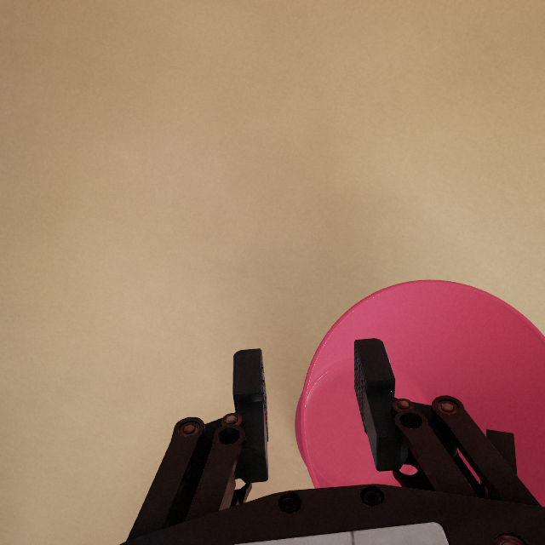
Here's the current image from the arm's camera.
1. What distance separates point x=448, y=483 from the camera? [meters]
0.118
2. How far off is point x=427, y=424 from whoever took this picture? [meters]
0.132
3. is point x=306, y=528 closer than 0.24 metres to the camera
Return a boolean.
True
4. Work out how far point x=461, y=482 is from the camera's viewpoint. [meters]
0.118
